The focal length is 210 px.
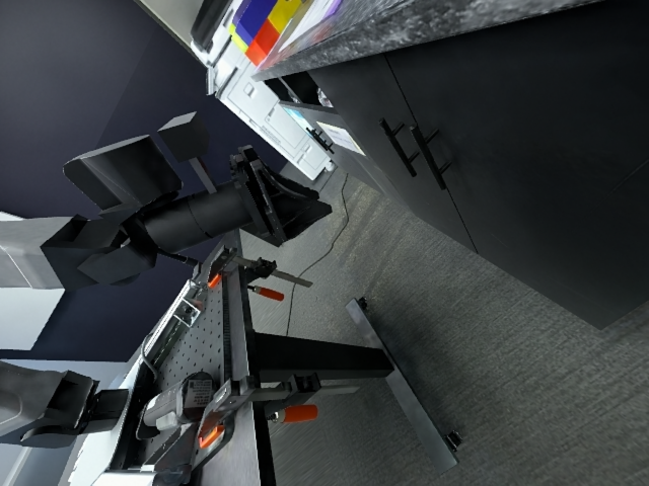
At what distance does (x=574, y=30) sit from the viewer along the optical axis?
0.432 ft

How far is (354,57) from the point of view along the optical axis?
296mm

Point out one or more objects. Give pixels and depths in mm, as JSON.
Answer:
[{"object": "red block", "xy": [264, 36], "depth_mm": 810}, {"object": "grey cylinder", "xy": [171, 414], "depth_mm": 265}, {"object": "yellow block", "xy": [281, 10], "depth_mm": 801}, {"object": "cabinet door", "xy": [331, 116], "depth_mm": 661}, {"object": "blue big brick", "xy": [244, 27], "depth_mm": 772}]

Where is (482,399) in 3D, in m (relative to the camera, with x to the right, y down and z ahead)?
(0.497, 0.494, 0.647)

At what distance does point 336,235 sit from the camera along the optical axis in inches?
55.88

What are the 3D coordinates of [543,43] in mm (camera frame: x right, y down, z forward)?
(157, -144, 147)

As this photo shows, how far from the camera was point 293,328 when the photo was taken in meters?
1.322

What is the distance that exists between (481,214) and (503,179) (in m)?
0.168

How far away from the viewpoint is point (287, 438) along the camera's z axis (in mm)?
1033

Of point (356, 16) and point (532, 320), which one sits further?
point (532, 320)

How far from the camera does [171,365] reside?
42.1cm

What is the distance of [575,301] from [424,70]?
1.962 ft

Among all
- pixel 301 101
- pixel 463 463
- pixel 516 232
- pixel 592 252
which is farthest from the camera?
pixel 301 101

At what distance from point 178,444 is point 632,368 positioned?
38.13 inches

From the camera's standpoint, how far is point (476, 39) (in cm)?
17.7

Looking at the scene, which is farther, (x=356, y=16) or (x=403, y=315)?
(x=403, y=315)

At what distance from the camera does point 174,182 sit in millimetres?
215

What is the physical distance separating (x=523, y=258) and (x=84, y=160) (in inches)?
28.90
